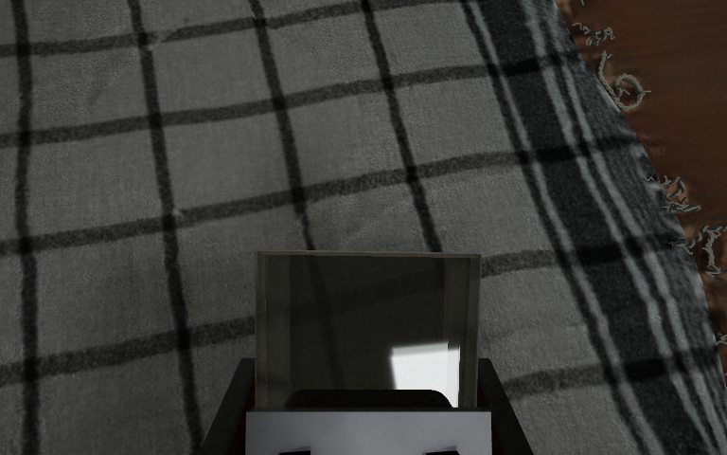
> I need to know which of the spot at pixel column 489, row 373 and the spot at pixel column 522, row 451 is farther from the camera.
The spot at pixel column 489, row 373.
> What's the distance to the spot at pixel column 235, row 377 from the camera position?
14.0 centimeters.
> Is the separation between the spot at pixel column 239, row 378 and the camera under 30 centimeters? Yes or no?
Yes.
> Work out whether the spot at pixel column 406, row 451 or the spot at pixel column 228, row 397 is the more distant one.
The spot at pixel column 228, row 397.
